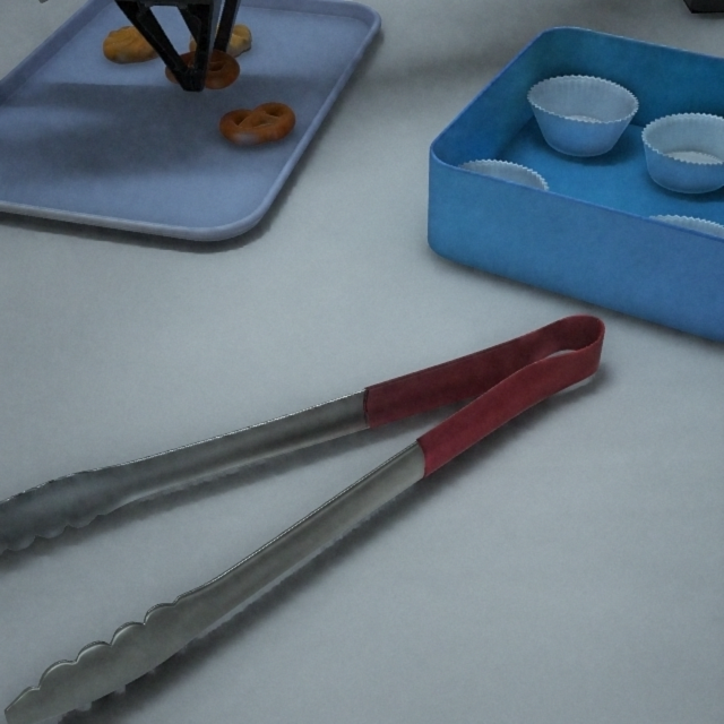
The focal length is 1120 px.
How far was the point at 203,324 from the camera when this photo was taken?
1.855ft

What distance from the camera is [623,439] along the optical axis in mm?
499

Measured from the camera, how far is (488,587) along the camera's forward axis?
438mm

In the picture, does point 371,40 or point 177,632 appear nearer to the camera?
point 177,632

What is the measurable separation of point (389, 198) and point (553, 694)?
33.2cm

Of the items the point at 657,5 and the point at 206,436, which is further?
the point at 657,5

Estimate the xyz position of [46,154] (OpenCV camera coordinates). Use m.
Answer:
(-0.194, -0.128, 0.689)

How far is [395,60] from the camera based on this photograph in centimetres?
78.4

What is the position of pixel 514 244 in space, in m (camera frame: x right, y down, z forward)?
(0.078, -0.060, 0.573)

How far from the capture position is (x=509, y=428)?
50.5 centimetres

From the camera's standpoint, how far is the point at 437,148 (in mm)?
593

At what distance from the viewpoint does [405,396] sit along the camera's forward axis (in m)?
0.507

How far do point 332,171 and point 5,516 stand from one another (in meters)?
0.312

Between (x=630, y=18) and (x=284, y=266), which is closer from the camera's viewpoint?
(x=284, y=266)

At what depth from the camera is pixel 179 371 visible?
0.538 metres

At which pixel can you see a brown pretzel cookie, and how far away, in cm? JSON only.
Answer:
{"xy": [223, 68], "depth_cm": 70.7}

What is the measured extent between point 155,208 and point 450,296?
18.4cm

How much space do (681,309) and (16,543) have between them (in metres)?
0.325

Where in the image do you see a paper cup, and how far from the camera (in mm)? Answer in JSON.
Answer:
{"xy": [675, 163], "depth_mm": 629}
